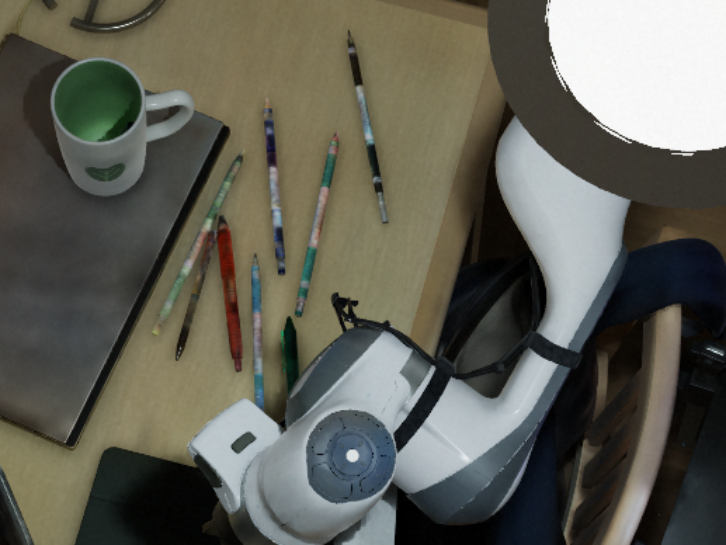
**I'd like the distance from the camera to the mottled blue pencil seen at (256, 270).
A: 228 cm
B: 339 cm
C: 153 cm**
B

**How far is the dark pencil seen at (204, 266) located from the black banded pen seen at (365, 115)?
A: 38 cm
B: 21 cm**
B

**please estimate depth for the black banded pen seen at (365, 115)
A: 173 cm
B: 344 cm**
B

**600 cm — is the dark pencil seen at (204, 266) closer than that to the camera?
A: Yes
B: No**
A

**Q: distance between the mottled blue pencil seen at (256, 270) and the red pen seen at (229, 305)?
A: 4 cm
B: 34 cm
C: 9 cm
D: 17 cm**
A

